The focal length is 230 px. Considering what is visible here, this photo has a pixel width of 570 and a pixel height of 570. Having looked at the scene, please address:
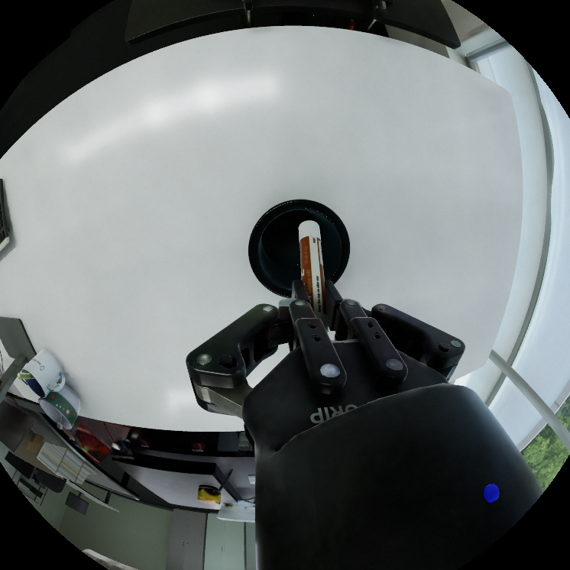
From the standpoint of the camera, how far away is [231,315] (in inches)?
13.81

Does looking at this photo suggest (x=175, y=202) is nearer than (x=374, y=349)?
No

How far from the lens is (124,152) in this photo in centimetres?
23.8

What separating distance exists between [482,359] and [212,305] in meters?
0.74

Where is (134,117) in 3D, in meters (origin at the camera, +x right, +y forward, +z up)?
(-0.219, 0.219, 0.246)

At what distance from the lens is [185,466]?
25.28 inches

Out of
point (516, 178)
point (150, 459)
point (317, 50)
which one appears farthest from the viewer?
point (150, 459)

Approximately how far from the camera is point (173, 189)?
10.68 inches

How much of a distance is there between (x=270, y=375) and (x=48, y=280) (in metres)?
0.53

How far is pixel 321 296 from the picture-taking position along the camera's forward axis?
155 millimetres

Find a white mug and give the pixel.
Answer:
(44, 376)

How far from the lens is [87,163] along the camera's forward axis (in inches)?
9.11

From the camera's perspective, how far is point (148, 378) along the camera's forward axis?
0.40 m

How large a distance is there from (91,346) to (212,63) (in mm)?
566

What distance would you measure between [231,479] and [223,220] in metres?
1.06

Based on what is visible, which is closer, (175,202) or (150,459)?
(175,202)

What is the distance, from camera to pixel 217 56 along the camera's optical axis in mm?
197

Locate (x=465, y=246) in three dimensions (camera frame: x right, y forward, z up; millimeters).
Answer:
(343, 337, 74)
